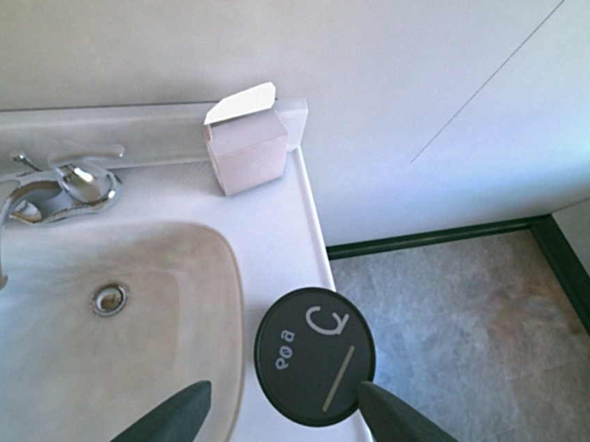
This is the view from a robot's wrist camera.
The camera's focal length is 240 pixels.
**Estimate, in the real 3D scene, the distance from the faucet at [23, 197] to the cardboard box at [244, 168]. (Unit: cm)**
21.7 cm

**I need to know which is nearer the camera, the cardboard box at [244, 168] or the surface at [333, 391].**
the surface at [333, 391]

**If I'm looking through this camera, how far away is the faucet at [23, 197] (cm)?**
22.1 cm

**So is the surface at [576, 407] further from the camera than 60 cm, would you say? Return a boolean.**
true

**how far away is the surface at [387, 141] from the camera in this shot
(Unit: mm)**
425 mm

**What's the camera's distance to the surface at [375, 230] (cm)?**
95.2 cm

